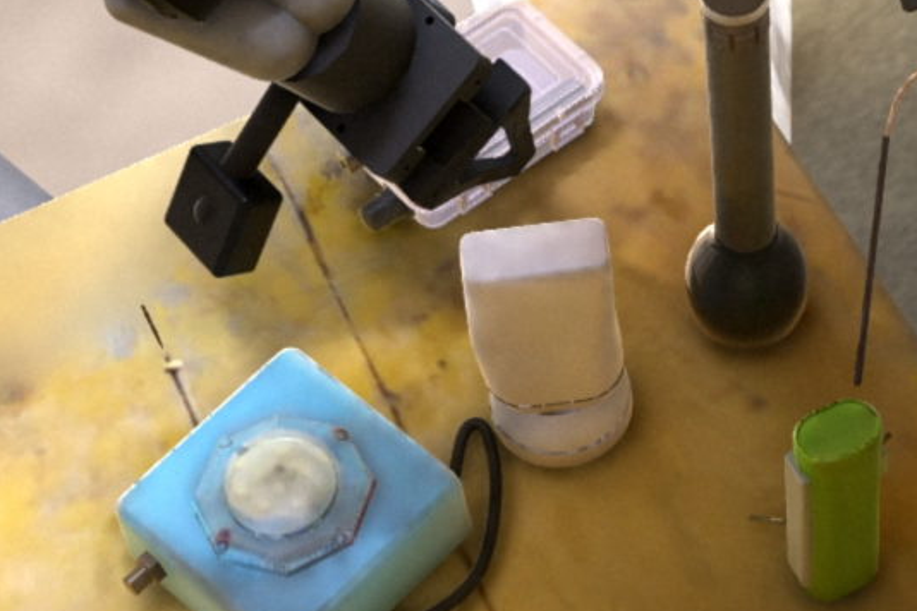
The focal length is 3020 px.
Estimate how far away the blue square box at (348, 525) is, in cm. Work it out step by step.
Physical span ≈ 13.6 cm
Opposite edges: (163, 456), (483, 576)
Span in the image = √((483 − 163)² + (576 − 456)²) = 342 px
Distance = focal length × physical span / span in the image = 3020 × 13.6 / 342 = 120.1 cm
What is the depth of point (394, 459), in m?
1.188
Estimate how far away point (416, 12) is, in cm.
122.3
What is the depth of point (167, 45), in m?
2.390
